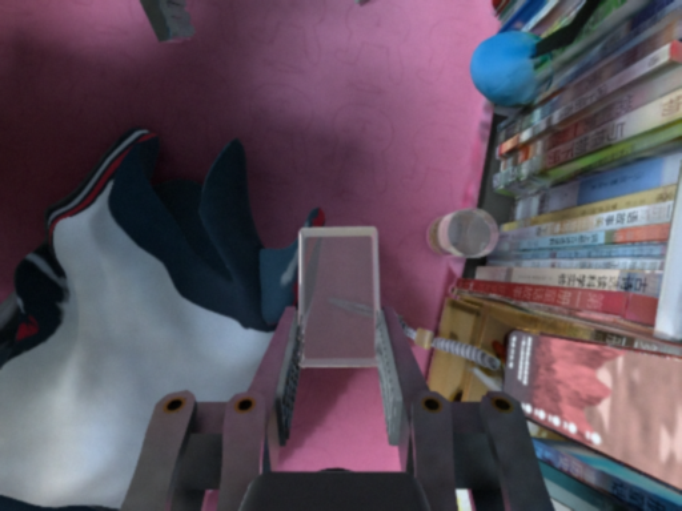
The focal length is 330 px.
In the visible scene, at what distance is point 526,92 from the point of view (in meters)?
0.337

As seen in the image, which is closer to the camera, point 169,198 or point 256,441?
point 256,441

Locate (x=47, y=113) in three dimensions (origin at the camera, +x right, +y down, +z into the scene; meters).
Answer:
(-0.324, -0.157, 0.363)

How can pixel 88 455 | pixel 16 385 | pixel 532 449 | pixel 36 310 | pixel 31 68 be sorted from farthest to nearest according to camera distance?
pixel 31 68, pixel 36 310, pixel 16 385, pixel 88 455, pixel 532 449

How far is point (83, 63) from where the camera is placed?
0.367 m

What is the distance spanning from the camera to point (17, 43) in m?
0.361

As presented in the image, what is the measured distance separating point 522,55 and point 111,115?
435 mm

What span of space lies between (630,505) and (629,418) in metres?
0.063

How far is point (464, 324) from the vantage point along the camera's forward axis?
1.127 feet

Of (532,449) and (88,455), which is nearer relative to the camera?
(532,449)

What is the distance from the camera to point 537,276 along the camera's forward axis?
1.012ft

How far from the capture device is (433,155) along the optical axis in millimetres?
403

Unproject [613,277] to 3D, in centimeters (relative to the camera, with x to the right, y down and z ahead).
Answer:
(19.3, 1.6, 23.4)

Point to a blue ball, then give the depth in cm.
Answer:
[505,57], 31.8 cm

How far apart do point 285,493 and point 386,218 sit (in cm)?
36.9

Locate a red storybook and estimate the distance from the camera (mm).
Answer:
[609,302], 197 mm

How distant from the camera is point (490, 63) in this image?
1.072ft

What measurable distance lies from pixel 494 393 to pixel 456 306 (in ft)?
0.927

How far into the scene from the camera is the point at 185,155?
37.6cm

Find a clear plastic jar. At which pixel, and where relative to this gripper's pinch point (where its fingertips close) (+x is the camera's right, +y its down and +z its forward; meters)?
(472,238), offset (0.142, -0.053, 0.198)

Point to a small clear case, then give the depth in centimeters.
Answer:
[352,338], 14.2 centimeters
